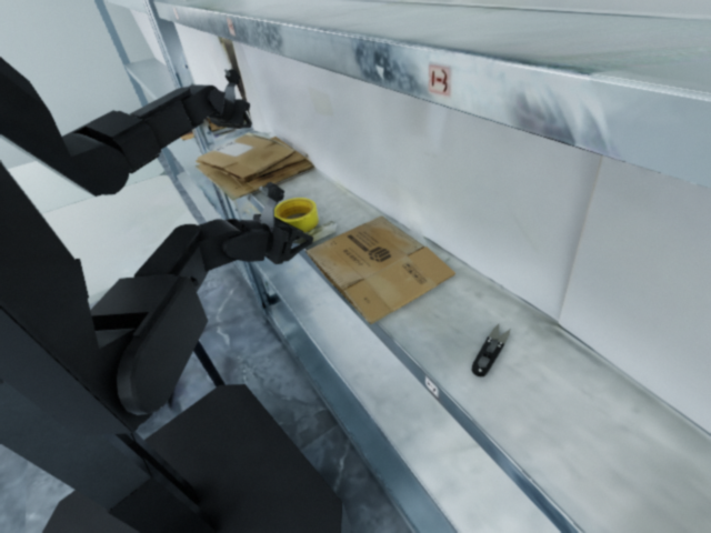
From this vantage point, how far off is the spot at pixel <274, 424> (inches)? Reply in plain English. The spot at pixel <274, 424> sits about 43.7 inches away.
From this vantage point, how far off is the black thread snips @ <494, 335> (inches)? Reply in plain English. The black thread snips @ <494, 335> sits about 21.7 inches away.
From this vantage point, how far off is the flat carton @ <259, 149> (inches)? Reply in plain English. The flat carton @ <259, 149> sits about 41.9 inches away.
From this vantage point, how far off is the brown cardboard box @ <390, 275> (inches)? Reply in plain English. The brown cardboard box @ <390, 275> sits about 25.9 inches away.
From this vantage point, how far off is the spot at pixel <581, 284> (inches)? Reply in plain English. The spot at pixel <581, 284> sits about 18.5 inches away.
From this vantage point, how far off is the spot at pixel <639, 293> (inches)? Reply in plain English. The spot at pixel <639, 293> sits about 15.9 inches away.
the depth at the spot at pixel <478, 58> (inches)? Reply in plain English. 9.7 inches from the camera.
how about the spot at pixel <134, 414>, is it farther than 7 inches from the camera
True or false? True.
